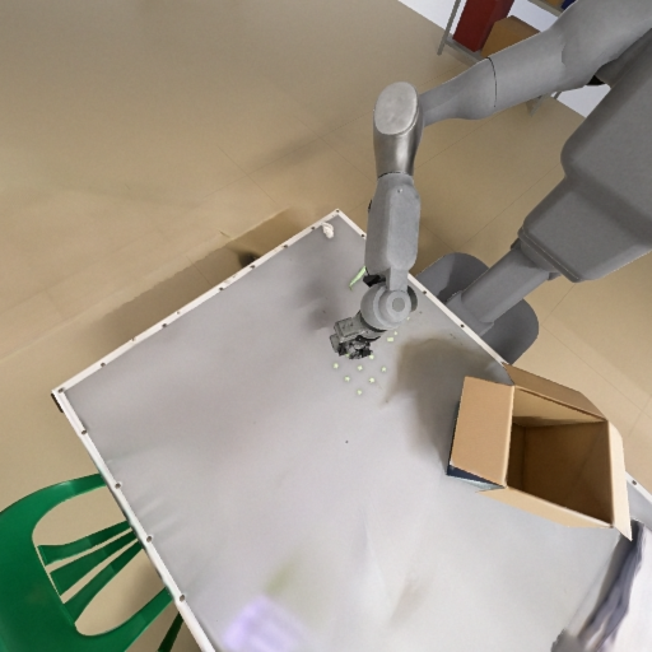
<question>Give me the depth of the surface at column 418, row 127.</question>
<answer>0.522 meters</answer>
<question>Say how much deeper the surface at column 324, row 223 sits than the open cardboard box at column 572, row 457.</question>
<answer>0.369 meters</answer>
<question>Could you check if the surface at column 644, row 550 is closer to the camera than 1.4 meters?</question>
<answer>yes</answer>
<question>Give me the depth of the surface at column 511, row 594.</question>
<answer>0.669 meters</answer>
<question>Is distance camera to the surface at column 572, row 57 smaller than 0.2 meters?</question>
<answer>no</answer>
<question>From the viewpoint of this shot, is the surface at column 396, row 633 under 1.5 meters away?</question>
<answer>yes</answer>
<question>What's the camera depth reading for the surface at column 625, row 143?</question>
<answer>0.462 meters</answer>
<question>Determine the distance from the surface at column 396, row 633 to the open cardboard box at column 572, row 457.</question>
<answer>0.544 meters</answer>
